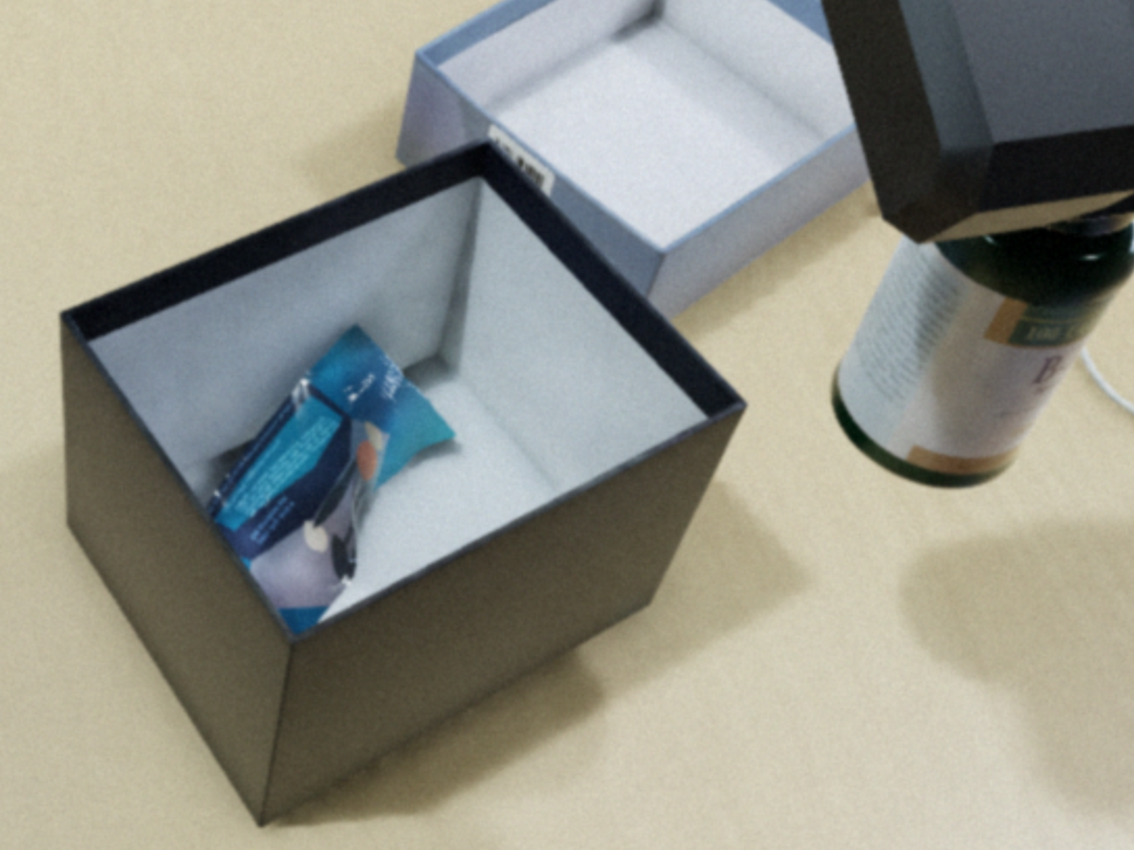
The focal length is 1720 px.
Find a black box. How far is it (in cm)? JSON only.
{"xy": [632, 465], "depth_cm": 45.8}
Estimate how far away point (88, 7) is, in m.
0.719
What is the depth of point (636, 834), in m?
0.508
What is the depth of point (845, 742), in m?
0.535
